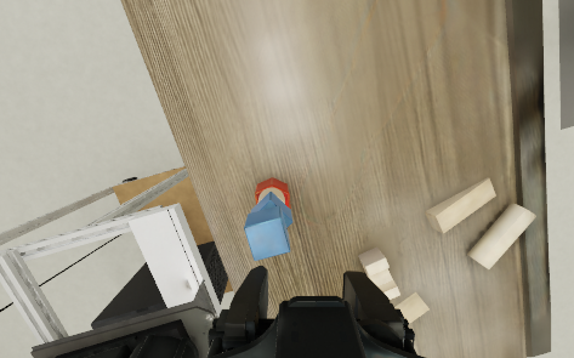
Can you tell if the blue cube located at (263,244) is closer to the camera than the red hexagonal block located at (274,185)?
Yes

What distance separates the wooden cylinder located at (487,255) from the camera? Round it.
About 33 cm

Looking at this photo, what's the depth of the wooden block located at (482,193)? Round it.
About 33 cm

At what distance from the camera does the point at (563,41) appear? Round it.
About 98 cm

Depth to the point at (481,191), please. Round it.
About 33 cm

How far back is the point at (560,41) relative to the point at (518,354), as seen by the camera? Round it.
About 57 cm

Determine whether the point at (370,236) is positioned at a distance of less than 21 cm from the camera.
No

